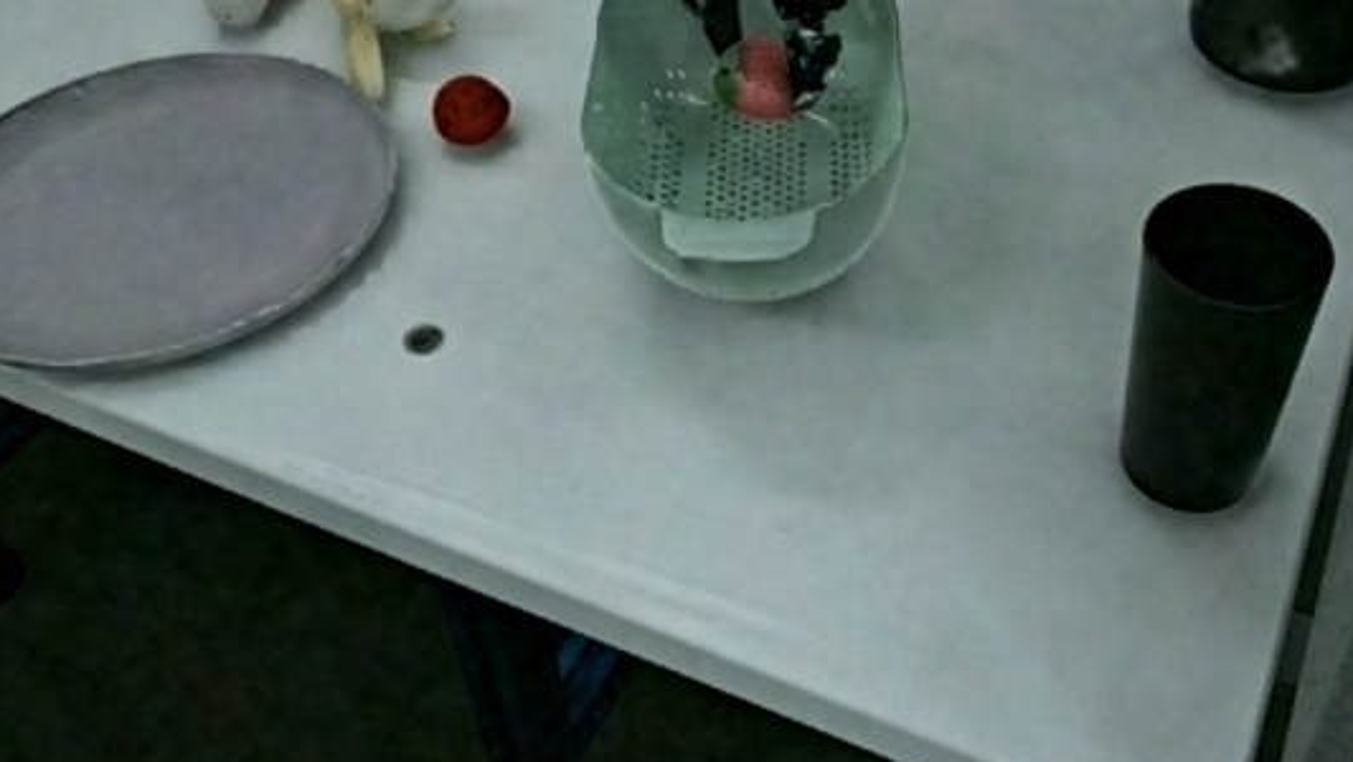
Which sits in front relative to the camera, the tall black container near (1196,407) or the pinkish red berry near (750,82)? Of the tall black container near (1196,407) and the pinkish red berry near (750,82), the camera is closer to the tall black container.
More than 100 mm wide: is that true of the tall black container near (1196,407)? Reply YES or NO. NO.
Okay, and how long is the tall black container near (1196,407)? The longest side of the tall black container near (1196,407) is approximately 160 mm.
